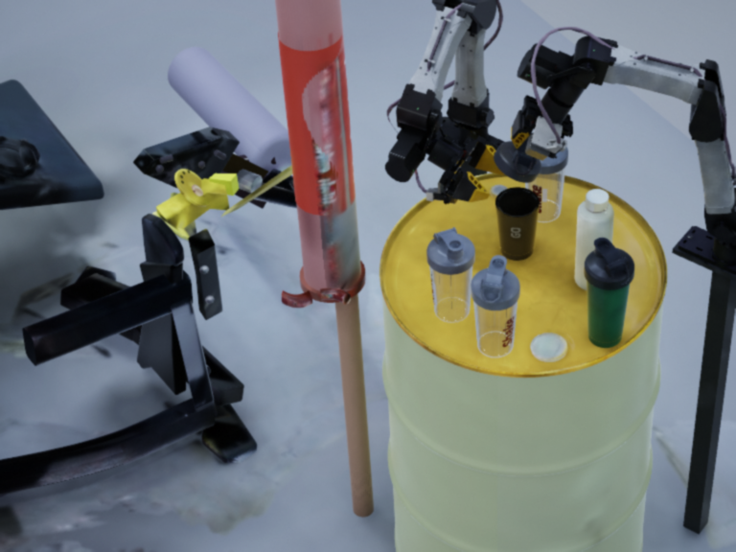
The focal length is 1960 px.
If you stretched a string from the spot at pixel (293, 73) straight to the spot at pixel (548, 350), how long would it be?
Roughly 0.73m.
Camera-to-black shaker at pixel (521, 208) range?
Roughly 3.98m.
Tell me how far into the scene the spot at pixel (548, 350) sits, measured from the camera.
Roughly 3.80m.
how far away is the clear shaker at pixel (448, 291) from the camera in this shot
Roughly 3.80m.
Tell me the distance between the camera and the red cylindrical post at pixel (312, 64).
Roughly 3.63m.
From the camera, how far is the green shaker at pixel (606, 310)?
Roughly 3.72m.
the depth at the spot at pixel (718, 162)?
Roughly 3.75m.
